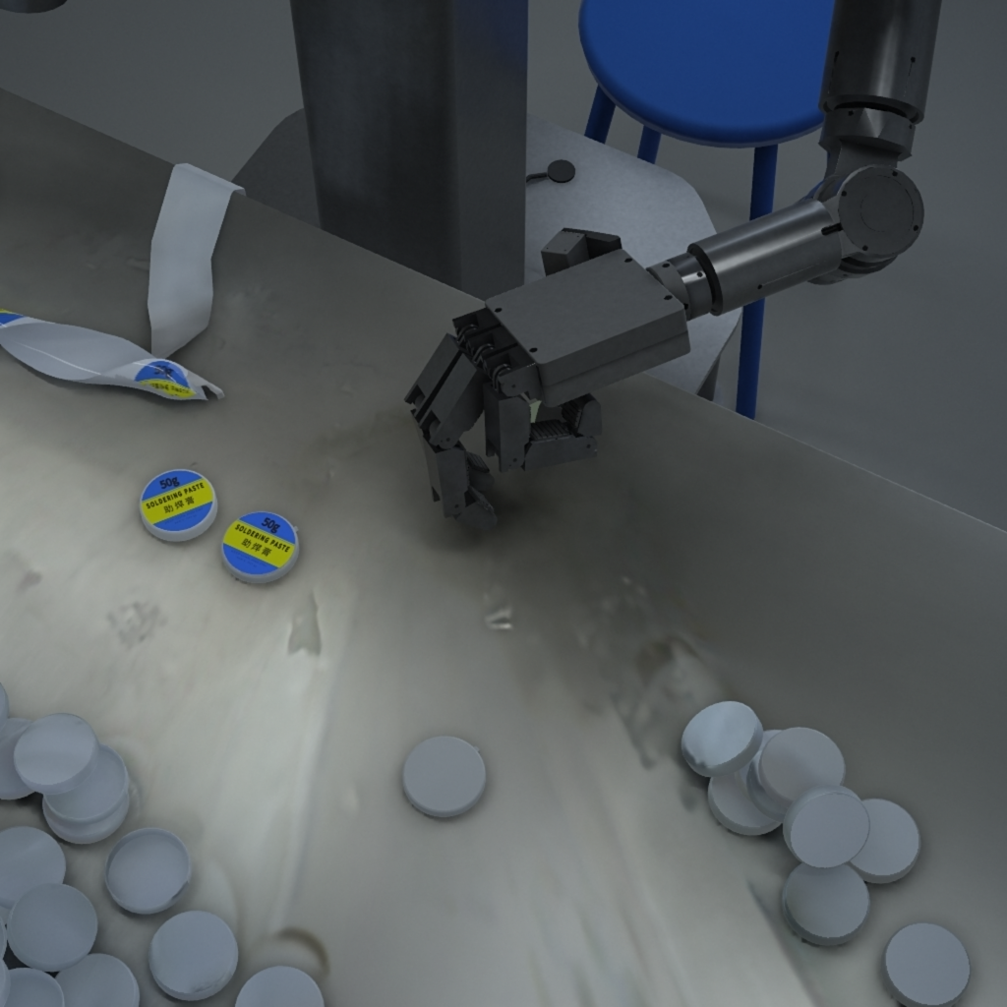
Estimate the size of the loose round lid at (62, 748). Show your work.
True size ≈ 5.1 cm
Edge pixels: (20, 777), (92, 729)
Size in the image = √((92 - 20)² + (777 - 729)²) = 87 px
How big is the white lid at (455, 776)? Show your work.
True size ≈ 5.2 cm
Edge pixels: (402, 776), (485, 776)
Size in the image = 485 - 402 = 83 px
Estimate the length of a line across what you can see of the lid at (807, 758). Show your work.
True size ≈ 5.2 cm
Edge pixels: (760, 779), (837, 746)
Size in the image = √((837 - 760)² + (779 - 746)²) = 84 px
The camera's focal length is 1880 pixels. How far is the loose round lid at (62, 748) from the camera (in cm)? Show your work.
Depth = focal length × true size / size in the image = 1880 × 5.1 / 87 = 110.2 cm
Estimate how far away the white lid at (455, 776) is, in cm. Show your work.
Depth = focal length × true size / size in the image = 1880 × 5.2 / 83 = 117.8 cm
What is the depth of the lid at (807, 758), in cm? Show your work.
Depth = focal length × true size / size in the image = 1880 × 5.2 / 84 = 116.4 cm
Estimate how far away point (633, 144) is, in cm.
243.2
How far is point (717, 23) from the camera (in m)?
1.914
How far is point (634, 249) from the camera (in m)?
1.820
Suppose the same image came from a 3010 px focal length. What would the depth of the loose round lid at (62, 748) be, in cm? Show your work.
Depth = focal length × true size / size in the image = 3010 × 5.1 / 87 = 176.4 cm
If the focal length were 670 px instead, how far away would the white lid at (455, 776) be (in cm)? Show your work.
Depth = focal length × true size / size in the image = 670 × 5.2 / 83 = 42.0 cm
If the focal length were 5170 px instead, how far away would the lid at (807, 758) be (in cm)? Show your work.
Depth = focal length × true size / size in the image = 5170 × 5.2 / 84 = 320.0 cm
